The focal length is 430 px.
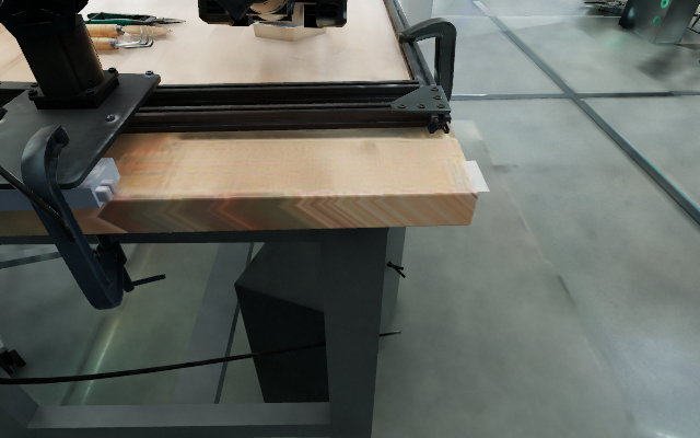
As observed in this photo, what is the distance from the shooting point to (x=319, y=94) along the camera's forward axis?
1.595ft

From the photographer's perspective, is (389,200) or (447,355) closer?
(389,200)

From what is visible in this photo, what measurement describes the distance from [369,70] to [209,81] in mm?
205

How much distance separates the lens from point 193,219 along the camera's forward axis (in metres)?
0.37

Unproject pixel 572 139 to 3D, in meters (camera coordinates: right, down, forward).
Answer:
(1.088, -0.388, 2.099)

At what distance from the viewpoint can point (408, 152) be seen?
41.3 cm

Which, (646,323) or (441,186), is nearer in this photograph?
(441,186)

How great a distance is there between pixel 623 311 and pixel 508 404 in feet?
1.74

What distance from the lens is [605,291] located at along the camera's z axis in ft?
4.53

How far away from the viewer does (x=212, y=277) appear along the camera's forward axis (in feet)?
3.33

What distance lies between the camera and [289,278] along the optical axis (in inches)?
30.59

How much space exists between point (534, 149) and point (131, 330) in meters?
1.81

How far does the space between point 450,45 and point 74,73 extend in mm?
471

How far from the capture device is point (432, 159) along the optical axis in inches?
15.94

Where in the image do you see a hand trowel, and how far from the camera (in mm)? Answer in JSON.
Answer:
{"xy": [107, 32], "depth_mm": 653}

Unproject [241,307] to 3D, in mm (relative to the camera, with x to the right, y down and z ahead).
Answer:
(-204, 165, 806)

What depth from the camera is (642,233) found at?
159.1 cm

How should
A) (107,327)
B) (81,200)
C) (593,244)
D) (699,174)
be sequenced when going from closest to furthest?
1. (81,200)
2. (107,327)
3. (593,244)
4. (699,174)
